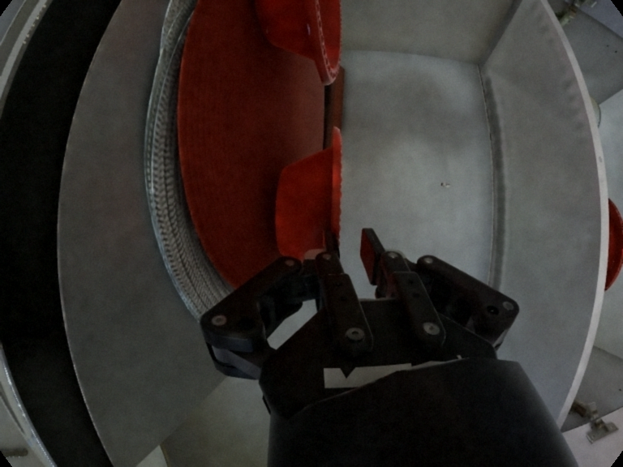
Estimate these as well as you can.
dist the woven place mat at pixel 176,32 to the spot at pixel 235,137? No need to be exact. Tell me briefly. Estimated: 7 centimetres.
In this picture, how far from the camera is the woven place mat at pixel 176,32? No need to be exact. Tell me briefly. It's about 9 centimetres away.
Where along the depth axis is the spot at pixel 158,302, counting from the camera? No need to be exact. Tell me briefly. 11 centimetres, roughly.
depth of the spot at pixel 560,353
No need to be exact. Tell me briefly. It's 20 centimetres away.
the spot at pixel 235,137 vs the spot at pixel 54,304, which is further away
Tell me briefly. I think the spot at pixel 235,137.
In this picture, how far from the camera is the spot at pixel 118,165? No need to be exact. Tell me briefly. Close to 8 centimetres.
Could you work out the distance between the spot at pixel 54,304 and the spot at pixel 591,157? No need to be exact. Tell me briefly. 45 centimetres or so.
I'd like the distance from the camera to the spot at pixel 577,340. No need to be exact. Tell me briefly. I'd estimate 17 centimetres.
